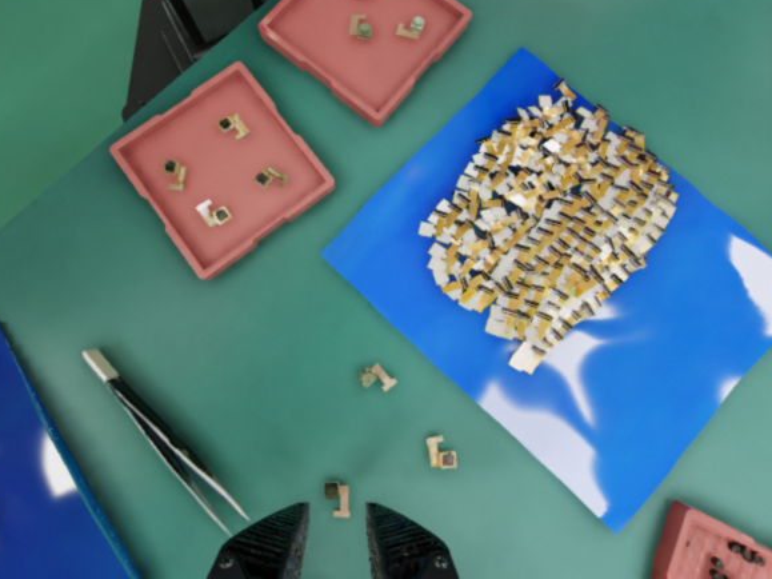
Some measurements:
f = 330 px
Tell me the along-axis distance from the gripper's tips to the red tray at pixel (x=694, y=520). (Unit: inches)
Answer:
About 0.4 inches.
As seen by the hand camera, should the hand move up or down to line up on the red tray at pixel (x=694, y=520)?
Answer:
Down.
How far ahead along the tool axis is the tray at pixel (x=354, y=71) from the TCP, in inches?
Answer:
About 0.5 inches.
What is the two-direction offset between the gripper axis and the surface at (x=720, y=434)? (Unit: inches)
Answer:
8.7 inches to the right and 1.2 inches up.
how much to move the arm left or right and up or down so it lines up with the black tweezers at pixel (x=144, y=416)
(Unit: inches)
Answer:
4.2 inches to the left and 1.7 inches up.
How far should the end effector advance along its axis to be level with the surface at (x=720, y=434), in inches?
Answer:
About 0.8 inches.
